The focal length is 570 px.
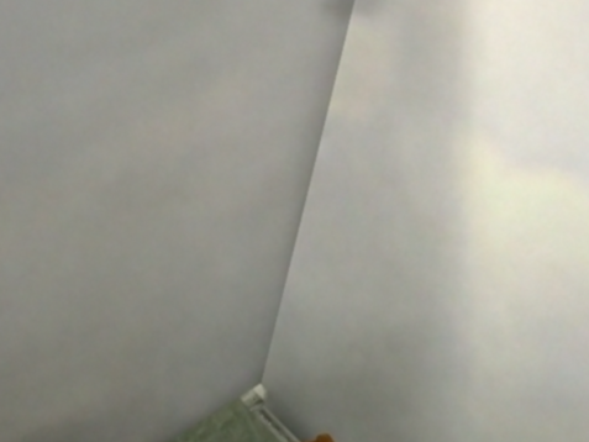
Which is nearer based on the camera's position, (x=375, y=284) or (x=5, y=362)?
(x=5, y=362)

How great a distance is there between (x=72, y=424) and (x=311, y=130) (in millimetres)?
532

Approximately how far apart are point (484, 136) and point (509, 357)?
0.982ft

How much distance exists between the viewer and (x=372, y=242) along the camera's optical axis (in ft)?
2.905

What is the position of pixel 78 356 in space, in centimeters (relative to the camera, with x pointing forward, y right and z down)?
(75.9, -27.5, 16.9)

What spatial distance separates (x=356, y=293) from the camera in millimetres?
939

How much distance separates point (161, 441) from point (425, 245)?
573mm

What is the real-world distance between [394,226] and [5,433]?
57.1 centimetres

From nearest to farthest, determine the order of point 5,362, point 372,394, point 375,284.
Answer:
point 5,362
point 375,284
point 372,394

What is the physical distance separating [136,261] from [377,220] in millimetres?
352

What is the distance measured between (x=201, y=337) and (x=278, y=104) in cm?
40.5

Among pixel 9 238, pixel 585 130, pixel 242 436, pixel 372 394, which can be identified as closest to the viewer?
pixel 9 238

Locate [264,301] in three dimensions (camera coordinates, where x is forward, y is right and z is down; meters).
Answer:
(1.033, -0.051, 0.139)

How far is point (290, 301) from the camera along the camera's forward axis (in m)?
1.057

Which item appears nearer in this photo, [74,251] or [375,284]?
[74,251]

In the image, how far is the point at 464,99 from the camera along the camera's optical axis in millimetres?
714

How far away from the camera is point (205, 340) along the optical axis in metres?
0.959

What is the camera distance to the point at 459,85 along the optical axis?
2.337ft

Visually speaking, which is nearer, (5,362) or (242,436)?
(5,362)

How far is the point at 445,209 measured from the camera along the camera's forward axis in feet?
2.564

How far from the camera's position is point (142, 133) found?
2.090 ft

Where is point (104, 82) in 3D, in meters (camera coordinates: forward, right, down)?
(0.567, -0.190, -0.140)

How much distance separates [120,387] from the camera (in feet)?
2.820
